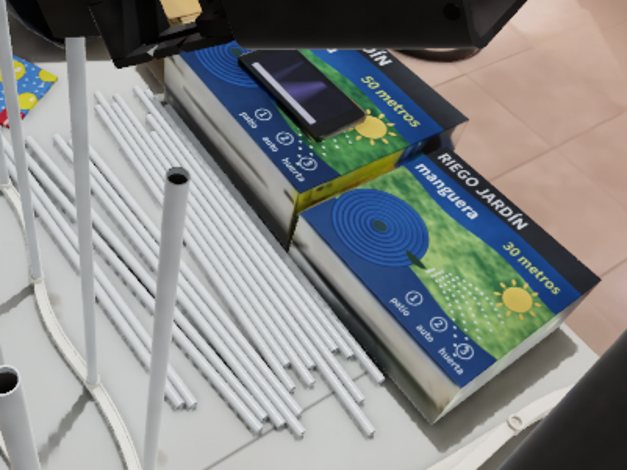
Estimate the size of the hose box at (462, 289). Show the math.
Physical size: about 25.2 cm
Opposite edges: (369, 181), (518, 355)
Size in pixels = sqrt((518 - 369)^2 + (355 - 181)^2) = 229 px
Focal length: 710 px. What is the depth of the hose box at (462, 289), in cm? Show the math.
Distance from the camera = focal length * physical size / size in pixels = 710 * 25.2 / 229 = 78.1 cm
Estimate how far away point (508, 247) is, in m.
0.82
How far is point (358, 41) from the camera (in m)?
0.23
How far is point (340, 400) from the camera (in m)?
0.78
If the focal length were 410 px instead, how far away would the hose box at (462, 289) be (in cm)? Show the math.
Distance from the camera = focal length * physical size / size in pixels = 410 * 25.2 / 229 = 45.1 cm
